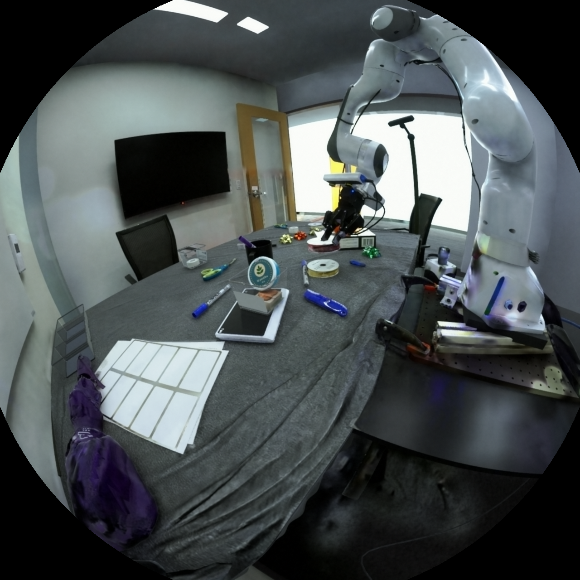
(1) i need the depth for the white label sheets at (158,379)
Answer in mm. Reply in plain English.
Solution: The white label sheets at (158,379) sit about 321 mm away.
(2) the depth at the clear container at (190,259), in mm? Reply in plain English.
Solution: Depth: 782 mm.
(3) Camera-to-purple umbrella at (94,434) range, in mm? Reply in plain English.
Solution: Somewhere near 166 mm.
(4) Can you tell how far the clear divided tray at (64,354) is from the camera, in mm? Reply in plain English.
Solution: It's 331 mm away.
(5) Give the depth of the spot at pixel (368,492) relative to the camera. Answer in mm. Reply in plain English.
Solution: Somewhere near 546 mm.
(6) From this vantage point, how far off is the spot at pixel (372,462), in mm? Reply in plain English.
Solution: It's about 576 mm away.
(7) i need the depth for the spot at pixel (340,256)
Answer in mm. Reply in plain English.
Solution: Depth: 781 mm.
